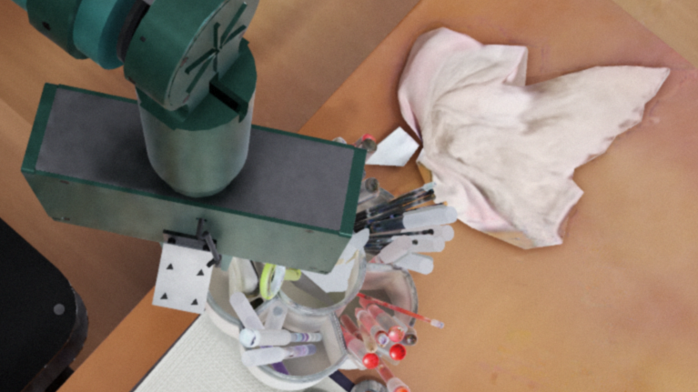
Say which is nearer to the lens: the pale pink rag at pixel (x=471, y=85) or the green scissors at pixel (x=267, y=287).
green scissors
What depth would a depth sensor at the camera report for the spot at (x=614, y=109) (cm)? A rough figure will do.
84
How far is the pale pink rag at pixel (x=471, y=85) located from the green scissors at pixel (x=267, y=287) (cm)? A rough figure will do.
26
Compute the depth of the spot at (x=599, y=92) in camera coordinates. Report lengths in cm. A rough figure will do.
84
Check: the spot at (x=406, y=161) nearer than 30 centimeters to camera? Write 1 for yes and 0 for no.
0
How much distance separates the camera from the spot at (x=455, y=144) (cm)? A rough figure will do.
77
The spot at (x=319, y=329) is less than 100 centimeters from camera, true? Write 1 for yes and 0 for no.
1
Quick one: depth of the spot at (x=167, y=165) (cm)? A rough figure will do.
39
